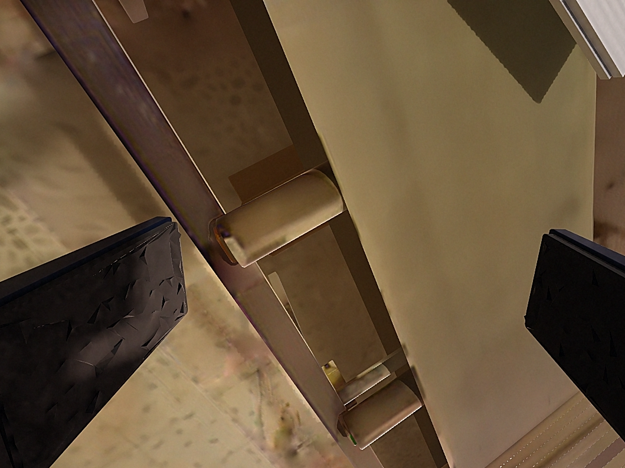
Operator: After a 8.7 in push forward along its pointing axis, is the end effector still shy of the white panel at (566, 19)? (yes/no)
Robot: Yes
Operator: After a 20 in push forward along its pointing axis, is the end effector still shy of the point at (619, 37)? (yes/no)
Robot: No
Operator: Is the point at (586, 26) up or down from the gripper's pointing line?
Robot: Up
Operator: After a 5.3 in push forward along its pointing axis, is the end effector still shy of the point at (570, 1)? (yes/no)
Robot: Yes
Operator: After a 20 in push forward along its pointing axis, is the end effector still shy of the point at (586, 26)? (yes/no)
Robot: No
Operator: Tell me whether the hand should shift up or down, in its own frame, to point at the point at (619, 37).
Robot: Up
